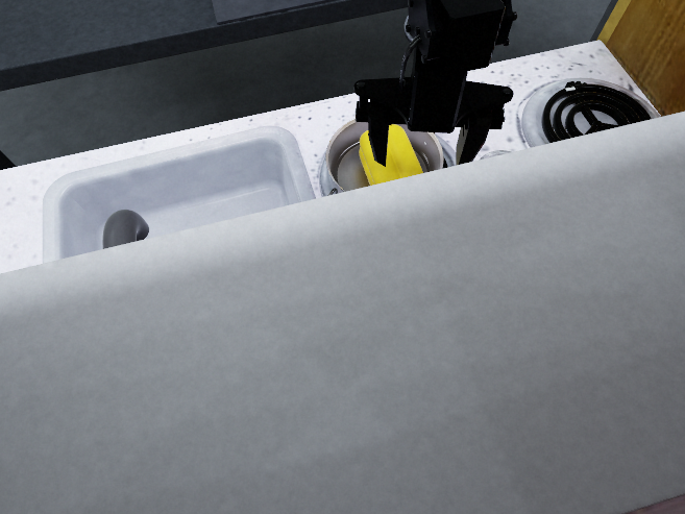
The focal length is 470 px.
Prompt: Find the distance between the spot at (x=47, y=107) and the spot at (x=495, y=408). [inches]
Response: 53.1 inches

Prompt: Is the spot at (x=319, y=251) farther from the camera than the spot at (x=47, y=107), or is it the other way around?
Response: the spot at (x=47, y=107)

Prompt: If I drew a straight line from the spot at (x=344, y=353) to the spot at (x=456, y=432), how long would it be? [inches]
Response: 1.8 inches

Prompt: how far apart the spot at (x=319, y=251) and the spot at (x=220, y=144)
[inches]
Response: 12.3 inches

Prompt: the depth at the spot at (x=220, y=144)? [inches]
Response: 18.0 inches

